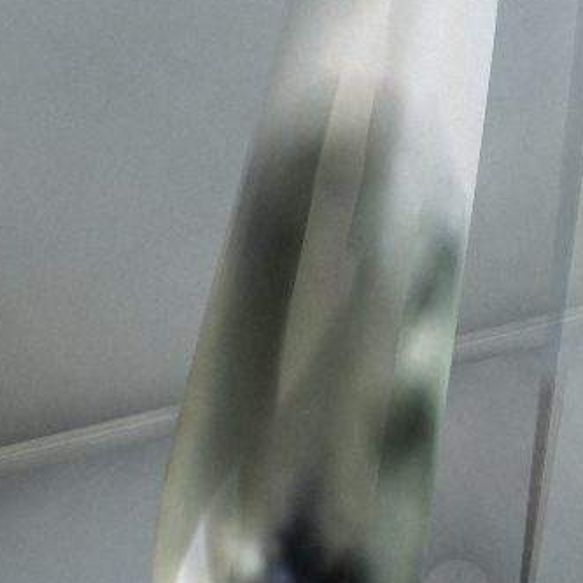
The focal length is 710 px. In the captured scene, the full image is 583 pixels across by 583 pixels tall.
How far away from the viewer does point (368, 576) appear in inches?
1.76

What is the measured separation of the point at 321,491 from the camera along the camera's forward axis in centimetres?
4.5

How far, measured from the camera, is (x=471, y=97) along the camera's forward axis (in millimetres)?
62

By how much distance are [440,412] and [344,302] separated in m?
0.01

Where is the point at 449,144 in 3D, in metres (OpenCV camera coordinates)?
(0.013, -0.012, 0.058)

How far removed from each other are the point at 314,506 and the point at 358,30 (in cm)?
3.8

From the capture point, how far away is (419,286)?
0.172ft

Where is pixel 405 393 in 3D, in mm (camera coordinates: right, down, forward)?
(8, 7, 49)

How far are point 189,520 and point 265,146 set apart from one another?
3.0 cm

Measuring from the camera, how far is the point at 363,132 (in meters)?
0.06

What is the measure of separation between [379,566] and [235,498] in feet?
0.04

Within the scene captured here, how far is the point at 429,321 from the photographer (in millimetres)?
52

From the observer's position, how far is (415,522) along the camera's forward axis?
0.05 m

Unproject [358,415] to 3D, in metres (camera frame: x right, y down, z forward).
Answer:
(0.004, 0.008, 0.047)

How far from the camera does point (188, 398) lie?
53 mm

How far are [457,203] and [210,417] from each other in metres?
0.03

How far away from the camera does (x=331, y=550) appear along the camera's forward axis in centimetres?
4.4
